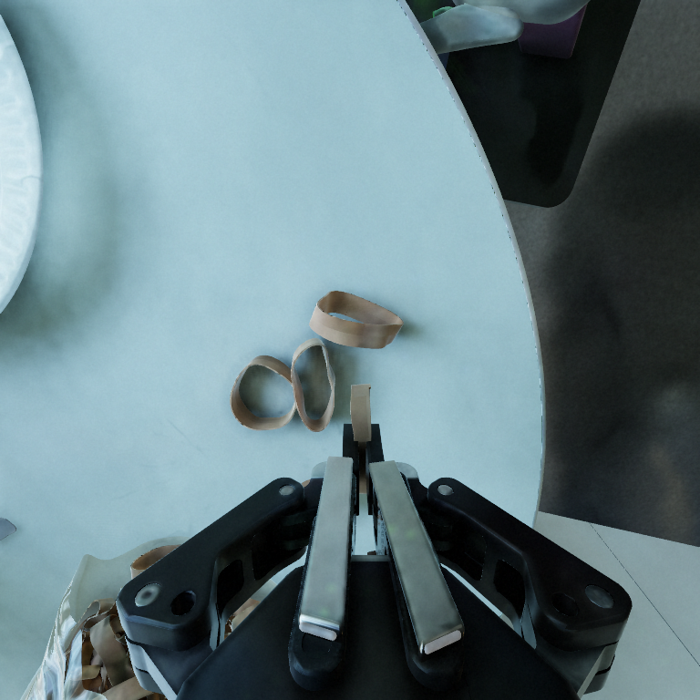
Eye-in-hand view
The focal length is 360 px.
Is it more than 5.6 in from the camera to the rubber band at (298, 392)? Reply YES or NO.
YES
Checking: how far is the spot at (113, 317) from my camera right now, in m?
About 0.208 m from the camera.
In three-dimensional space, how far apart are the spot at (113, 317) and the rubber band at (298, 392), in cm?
Straight line: 11.4 cm.
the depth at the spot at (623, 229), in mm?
That's 1215 mm.
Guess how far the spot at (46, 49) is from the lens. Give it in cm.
The camera is 16.5 cm from the spot at (46, 49).
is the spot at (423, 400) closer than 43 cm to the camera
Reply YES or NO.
YES
